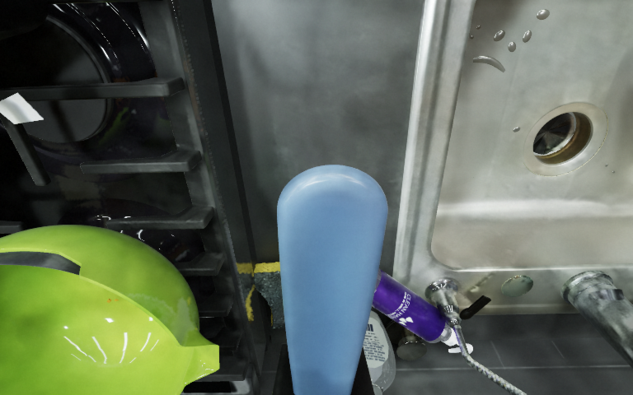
Q1. From where this photo was taken, how far away is the blue utensil near (333, 244)?
A1. The distance from the camera to the blue utensil near (333, 244) is 5.2 cm.

Q2. quick q: the stove grate near (157, 30) farther from cam than the sink faucet near (602, 296)?
A2. nope

Q3. Point (80, 32) vs the purple bottle near (417, 312): is the first one nearer the camera?
A3. yep

Q4. From this vantage point, how far off is point (400, 309)?
A4. Point (400, 309) sits 41.9 cm from the camera.

Q5. How far is the faucet hose near (458, 335) from where the picture was taken?
A5. The faucet hose near (458, 335) is at a depth of 40.2 cm.

Q6. In terms of distance from the camera, by what margin does point (158, 236) exceed point (166, 324)?
A6. The difference in camera distance, point (158, 236) minus point (166, 324), is 14.9 cm.

